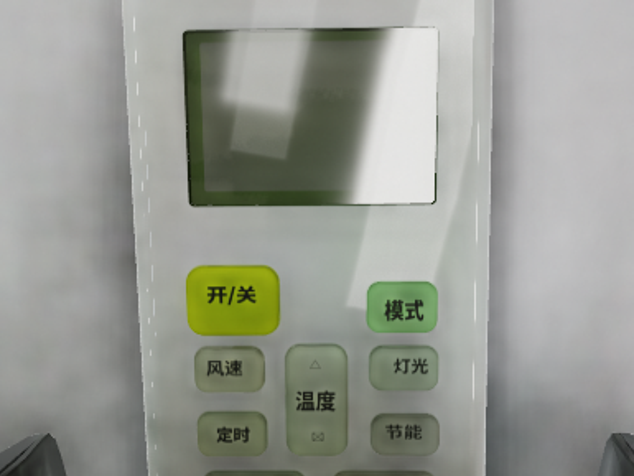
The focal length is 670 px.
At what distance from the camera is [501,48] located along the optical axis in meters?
0.114

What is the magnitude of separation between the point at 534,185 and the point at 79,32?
0.268ft

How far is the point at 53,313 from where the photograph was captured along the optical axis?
121mm

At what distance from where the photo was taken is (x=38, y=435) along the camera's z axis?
0.095 metres

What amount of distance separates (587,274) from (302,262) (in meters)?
0.052

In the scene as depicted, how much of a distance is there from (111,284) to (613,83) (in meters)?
0.093

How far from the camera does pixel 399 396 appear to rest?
10.3 cm

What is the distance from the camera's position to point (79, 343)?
121 millimetres

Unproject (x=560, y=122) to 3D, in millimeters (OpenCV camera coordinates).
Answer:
(41, -19, 115)

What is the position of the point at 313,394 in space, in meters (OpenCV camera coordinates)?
(-0.001, 0.024, 0.102)

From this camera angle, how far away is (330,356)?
0.101 meters

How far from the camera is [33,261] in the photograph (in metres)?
0.120

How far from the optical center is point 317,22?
98 millimetres
